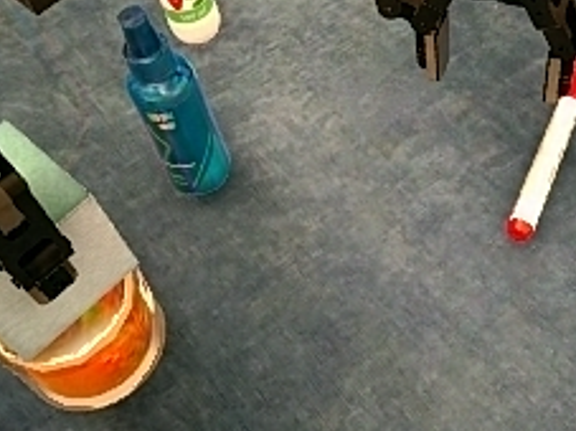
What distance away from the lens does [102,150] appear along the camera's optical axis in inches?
25.02

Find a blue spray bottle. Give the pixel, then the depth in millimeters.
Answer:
(186, 140), 548 millimeters

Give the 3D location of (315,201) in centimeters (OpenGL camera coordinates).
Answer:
(1.9, 1.0, -58.3)

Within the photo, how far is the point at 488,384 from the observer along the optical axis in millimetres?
499

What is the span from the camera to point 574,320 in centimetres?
50.9

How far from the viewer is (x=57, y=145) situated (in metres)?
0.65

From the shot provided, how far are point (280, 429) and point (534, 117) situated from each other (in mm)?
260

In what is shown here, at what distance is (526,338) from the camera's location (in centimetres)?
50.9

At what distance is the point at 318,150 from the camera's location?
60.4cm

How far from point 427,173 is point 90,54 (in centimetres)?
27.8

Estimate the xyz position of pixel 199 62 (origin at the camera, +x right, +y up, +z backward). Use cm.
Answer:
(-6.4, 11.4, -66.5)

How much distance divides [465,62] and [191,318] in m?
0.26

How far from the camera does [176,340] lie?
1.801 ft

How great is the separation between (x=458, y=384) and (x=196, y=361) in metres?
0.15

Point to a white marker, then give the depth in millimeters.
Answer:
(531, 206), 534 millimeters

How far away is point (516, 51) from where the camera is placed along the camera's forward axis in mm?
620

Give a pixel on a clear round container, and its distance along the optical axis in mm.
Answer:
(90, 389), 511 mm
